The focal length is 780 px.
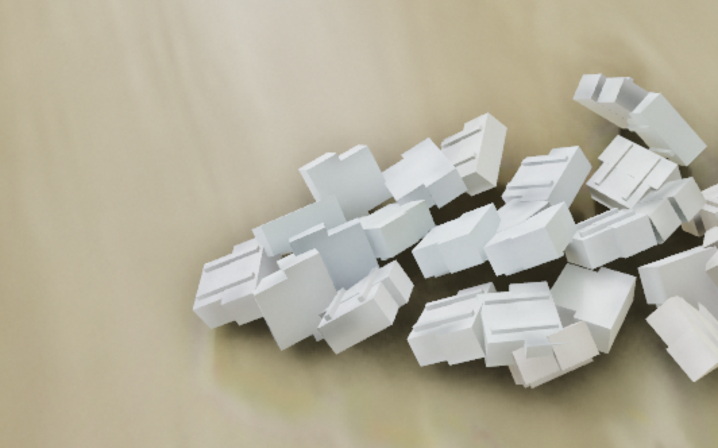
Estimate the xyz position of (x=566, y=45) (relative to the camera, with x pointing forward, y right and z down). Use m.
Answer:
(0.134, 0.037, -0.032)

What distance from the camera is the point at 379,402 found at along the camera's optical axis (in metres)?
0.100

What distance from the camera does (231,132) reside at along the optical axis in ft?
0.425

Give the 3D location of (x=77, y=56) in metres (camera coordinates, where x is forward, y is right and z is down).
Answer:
(0.144, -0.048, -0.030)

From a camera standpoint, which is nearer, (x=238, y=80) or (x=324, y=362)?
(x=324, y=362)

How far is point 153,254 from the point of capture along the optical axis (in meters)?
0.118

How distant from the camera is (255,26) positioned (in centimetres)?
14.4

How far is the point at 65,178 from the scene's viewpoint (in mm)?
128

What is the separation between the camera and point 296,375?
0.104 metres

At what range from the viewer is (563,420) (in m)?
0.096

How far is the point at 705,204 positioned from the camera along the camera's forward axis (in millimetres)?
101

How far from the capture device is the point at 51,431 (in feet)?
0.341

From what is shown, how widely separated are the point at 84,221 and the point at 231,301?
33 mm

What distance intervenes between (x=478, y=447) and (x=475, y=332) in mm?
15

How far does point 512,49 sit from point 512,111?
0.015 meters

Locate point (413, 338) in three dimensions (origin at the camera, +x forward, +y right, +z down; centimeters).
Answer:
(9.7, 0.7, 1.4)

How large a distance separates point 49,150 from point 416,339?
7.0 cm

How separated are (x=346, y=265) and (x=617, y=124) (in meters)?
0.051
